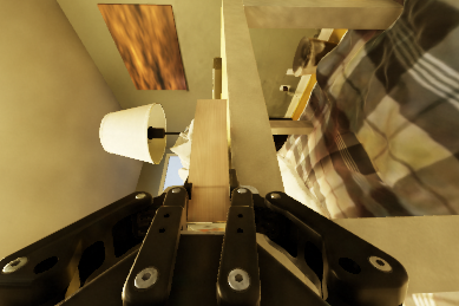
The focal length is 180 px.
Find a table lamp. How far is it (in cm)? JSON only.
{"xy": [143, 128], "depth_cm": 56.2}
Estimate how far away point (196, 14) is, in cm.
156.5
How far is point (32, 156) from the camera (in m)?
1.277
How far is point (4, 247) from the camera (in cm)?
110.9
